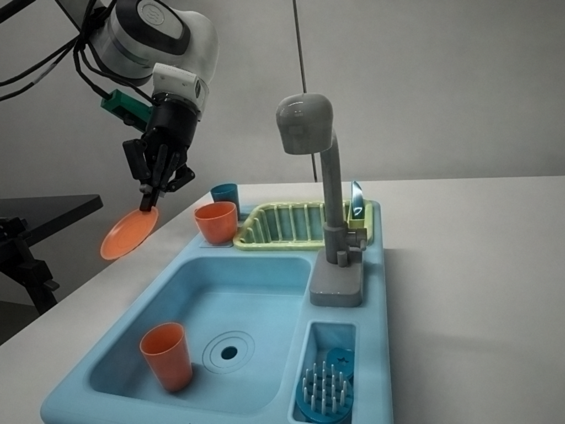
Comparing how far the orange cup seen at (x=169, y=369) and the blue utensil seen at (x=356, y=197) are from the camera, the farther is the blue utensil.
When the yellow green dish rack seen at (x=282, y=243) and the grey toy faucet seen at (x=346, y=265) are compared by camera distance, the farther is the yellow green dish rack.
Comparing the point at (x=180, y=167) with the point at (x=332, y=303), the object at greater depth is the point at (x=180, y=167).
The direct distance between the point at (x=180, y=167) and the blue brush seen at (x=332, y=390) works out to 451 mm.
The orange plate seen at (x=129, y=233) has a depth from the camera of 495 mm.
Between the point at (x=243, y=322) and the blue brush seen at (x=332, y=390), the one that lies farther from the camera is the point at (x=243, y=322).
From the viewpoint of this photo, the point at (x=51, y=259) is 1536 mm away.
